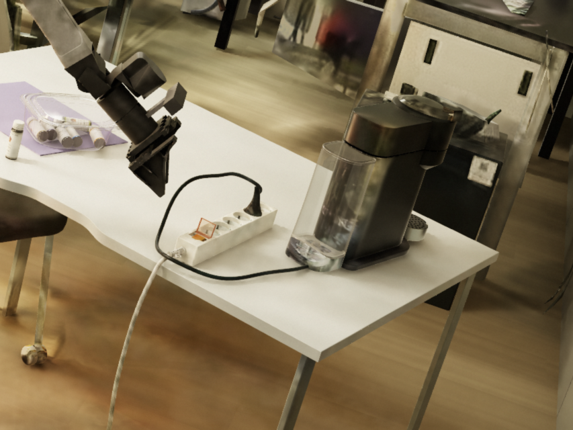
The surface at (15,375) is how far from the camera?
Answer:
It's about 3.78 m away.
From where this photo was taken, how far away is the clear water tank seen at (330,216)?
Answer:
I'd say 2.93 m.
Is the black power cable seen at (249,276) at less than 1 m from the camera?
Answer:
Nope
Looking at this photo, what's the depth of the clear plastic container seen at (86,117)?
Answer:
Roughly 3.19 m from the viewpoint.
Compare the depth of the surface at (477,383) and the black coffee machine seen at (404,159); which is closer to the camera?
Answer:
The black coffee machine seen at (404,159) is closest.
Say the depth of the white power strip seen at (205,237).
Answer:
Close to 2.88 m.
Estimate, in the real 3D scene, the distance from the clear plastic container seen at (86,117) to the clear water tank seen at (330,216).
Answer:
0.59 m or so.
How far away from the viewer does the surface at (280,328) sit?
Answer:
The camera is 2.71 m from the surface at (280,328).
